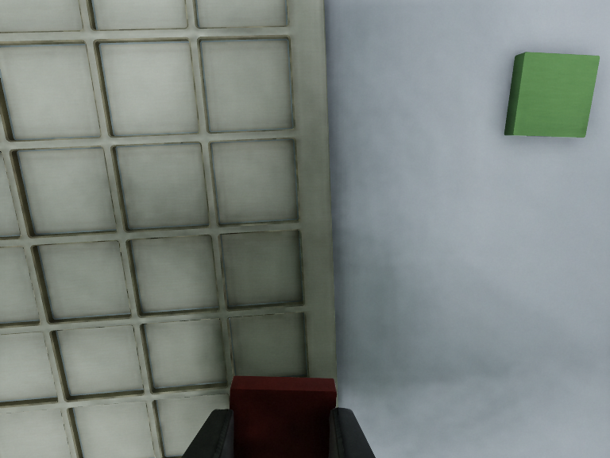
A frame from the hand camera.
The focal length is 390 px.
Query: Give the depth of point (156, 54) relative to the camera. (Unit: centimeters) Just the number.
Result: 11.3
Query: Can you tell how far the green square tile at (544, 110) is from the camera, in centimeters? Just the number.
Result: 12.4
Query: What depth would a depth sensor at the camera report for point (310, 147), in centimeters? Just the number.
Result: 11.9
